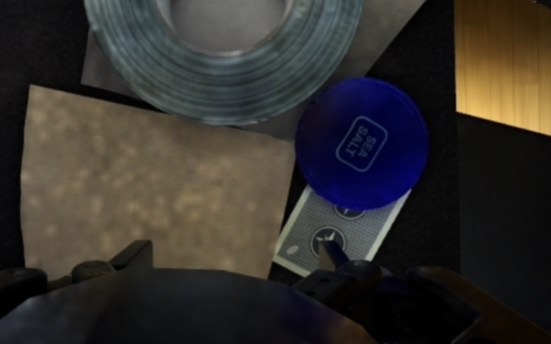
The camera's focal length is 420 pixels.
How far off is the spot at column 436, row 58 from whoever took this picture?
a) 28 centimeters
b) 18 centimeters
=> a)
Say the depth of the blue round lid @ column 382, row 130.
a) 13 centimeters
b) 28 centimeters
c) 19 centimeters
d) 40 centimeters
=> b)
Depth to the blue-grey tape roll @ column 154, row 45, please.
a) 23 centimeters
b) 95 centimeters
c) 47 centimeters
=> a)
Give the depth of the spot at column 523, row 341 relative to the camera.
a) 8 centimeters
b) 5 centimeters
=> a)
